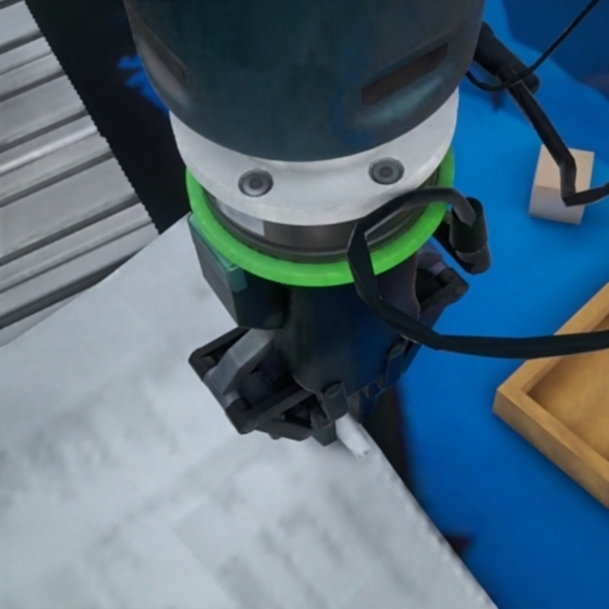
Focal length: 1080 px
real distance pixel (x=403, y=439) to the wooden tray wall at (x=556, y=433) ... 79 mm
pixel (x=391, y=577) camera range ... 505 mm
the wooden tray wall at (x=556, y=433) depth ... 532 mm
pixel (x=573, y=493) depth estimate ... 542 mm
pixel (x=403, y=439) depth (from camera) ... 561 mm
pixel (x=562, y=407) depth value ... 558 mm
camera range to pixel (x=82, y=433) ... 569 mm
